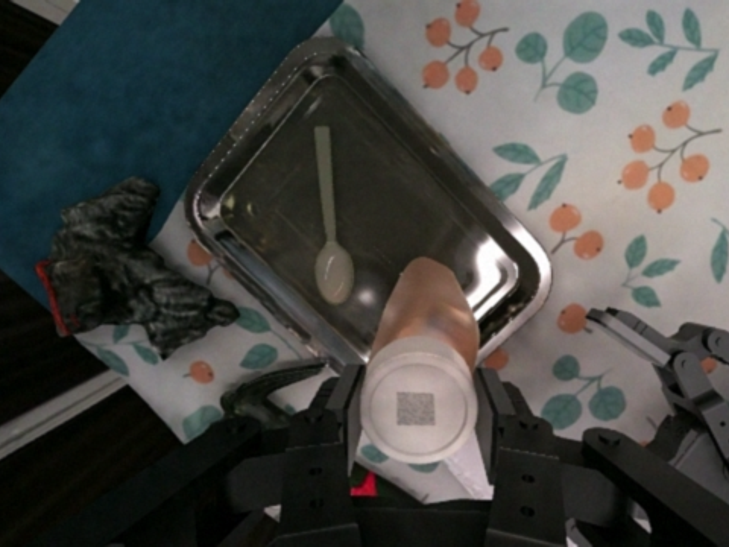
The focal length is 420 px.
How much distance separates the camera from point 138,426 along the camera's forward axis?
0.66m

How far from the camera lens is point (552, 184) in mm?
314

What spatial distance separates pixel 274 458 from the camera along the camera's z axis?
0.11 m

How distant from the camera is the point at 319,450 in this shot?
0.291 feet

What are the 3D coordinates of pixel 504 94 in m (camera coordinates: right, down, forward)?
(0.107, -0.136, 0.308)

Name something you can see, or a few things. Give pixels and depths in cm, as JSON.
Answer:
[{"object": "dark grey glove", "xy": [110, 268], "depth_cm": 34.6}, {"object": "spoon", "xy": [340, 274], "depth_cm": 34.3}]

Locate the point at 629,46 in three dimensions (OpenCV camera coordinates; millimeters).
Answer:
(196, -168, 291)

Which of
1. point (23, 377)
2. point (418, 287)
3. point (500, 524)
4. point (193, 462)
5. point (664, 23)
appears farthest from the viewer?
point (23, 377)

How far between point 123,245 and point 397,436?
0.948 feet

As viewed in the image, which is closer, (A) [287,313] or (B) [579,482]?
(B) [579,482]

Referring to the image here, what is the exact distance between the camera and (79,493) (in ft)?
1.72

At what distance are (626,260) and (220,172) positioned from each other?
32.5 centimetres

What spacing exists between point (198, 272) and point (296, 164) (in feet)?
0.40

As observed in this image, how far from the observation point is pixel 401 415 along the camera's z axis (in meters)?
0.14

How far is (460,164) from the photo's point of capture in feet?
1.00

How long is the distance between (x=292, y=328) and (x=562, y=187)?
0.790 feet

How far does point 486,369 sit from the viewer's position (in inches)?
5.64

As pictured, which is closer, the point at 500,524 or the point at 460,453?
the point at 500,524
